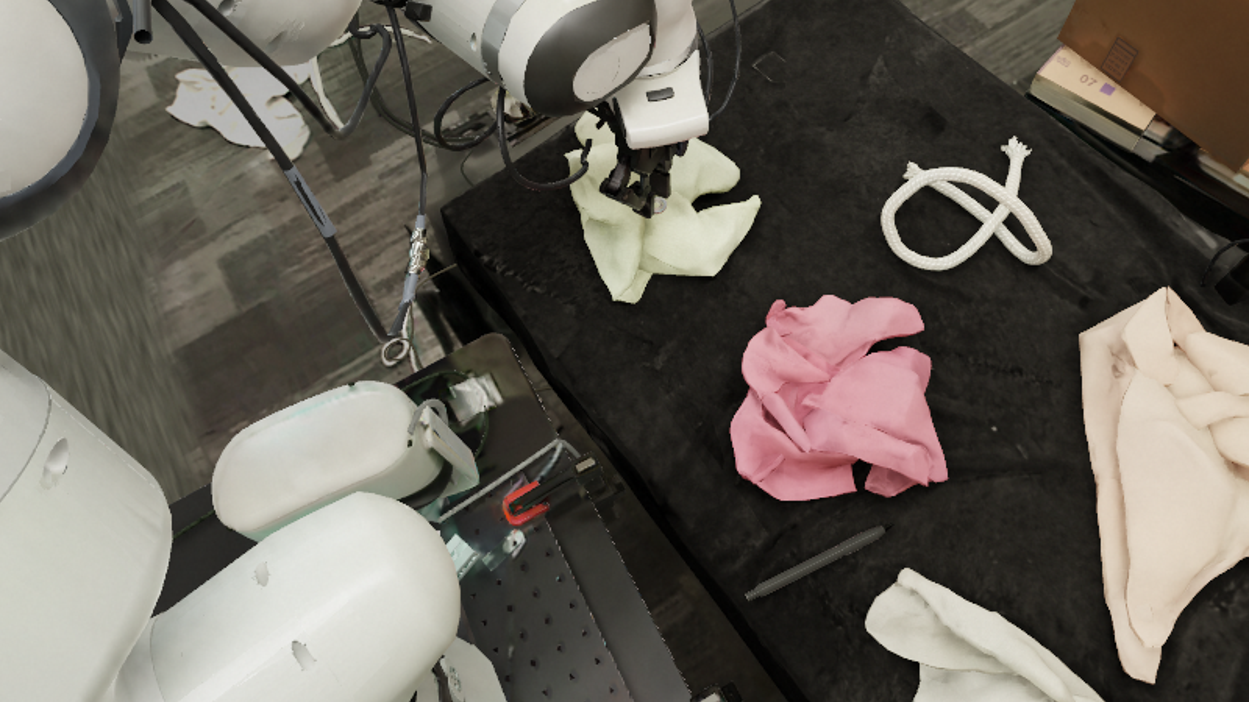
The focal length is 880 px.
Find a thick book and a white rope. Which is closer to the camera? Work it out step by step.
Thick book: at (1090, 94), depth ≈ 137.4 cm
White rope: at (962, 255), depth ≈ 89.7 cm
Compare the depths: 89.7 < 137.4
Closer to the camera: white rope
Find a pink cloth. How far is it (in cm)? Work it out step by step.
Location: (862, 395)
Opposite edges: (833, 294), (840, 494)
Apparent size = √((840 − 833)² + (494 − 294)²) = 200 px
True size ≈ 19.0 cm
Depth = focal length × true size / apparent size = 880 × 19.0 / 200 = 83.6 cm
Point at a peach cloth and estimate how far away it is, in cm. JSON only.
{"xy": [1206, 429], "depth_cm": 75.2}
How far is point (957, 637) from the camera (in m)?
0.714
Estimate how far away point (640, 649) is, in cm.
78.0
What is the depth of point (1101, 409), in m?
0.797
